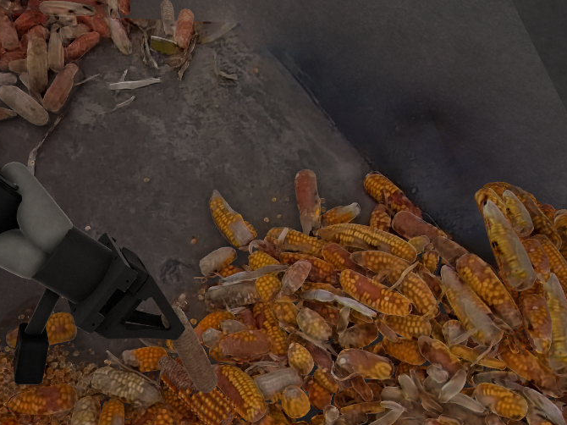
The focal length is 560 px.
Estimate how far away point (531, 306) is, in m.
0.677
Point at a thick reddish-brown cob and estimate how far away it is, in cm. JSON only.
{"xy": [60, 96], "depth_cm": 86.9}
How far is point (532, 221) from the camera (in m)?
0.776
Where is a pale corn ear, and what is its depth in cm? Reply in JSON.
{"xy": [85, 410], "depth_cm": 65.8}
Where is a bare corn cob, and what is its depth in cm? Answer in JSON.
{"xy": [204, 380], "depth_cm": 58.2}
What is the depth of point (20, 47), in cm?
88.8
